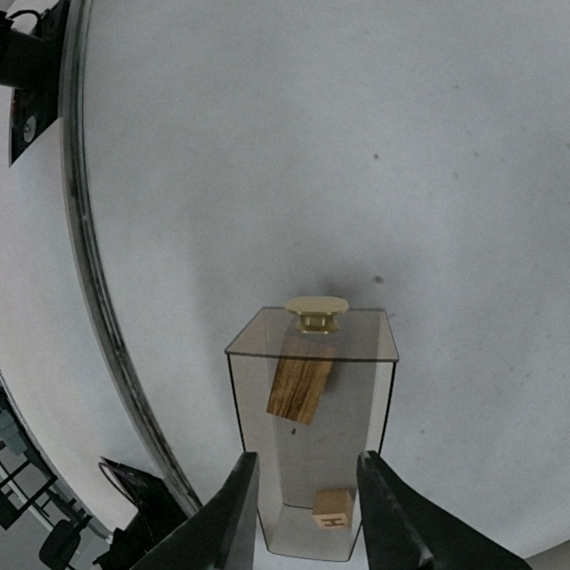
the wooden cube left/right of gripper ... right
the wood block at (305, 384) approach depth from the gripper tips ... 57 millimeters
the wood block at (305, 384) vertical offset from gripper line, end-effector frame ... up: 21 millimeters
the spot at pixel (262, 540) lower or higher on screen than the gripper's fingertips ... lower
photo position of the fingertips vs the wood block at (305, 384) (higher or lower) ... lower
